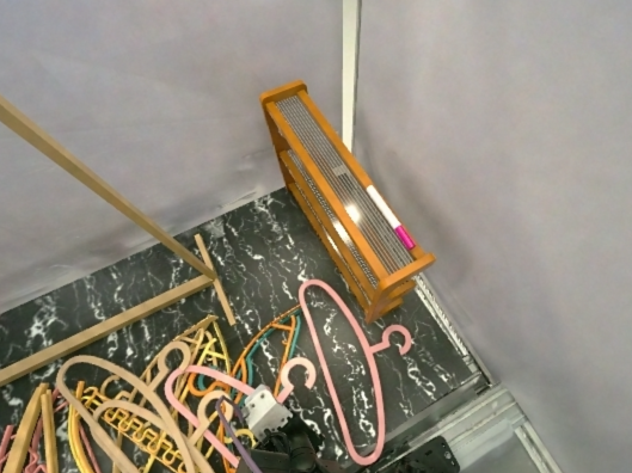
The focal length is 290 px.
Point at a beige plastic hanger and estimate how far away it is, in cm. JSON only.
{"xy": [172, 345], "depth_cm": 61.7}
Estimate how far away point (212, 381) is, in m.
0.672
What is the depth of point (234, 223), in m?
0.830
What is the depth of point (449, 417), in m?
0.656
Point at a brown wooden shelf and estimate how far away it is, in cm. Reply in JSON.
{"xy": [362, 243], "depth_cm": 47.7}
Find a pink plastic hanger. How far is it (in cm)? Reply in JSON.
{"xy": [367, 348], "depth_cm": 68.8}
